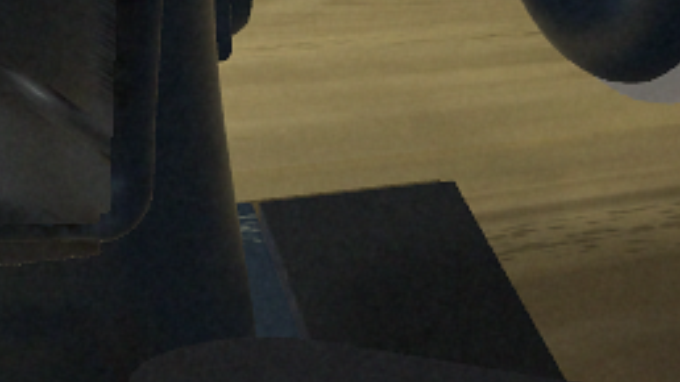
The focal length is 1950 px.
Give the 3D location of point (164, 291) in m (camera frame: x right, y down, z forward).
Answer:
(-0.025, 0.014, 0.280)

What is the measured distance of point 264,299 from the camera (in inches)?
15.05

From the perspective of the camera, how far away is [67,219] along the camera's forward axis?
0.829ft

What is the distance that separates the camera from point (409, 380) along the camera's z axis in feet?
0.64

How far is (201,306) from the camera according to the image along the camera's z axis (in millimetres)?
288

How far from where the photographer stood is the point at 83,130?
0.25 metres

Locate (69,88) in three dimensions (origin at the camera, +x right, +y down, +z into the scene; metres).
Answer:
(-0.034, -0.013, 0.243)

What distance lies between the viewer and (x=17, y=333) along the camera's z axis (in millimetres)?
268

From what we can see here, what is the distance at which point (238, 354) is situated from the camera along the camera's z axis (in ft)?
0.67

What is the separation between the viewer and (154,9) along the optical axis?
24.3 centimetres

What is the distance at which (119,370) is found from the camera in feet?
0.91
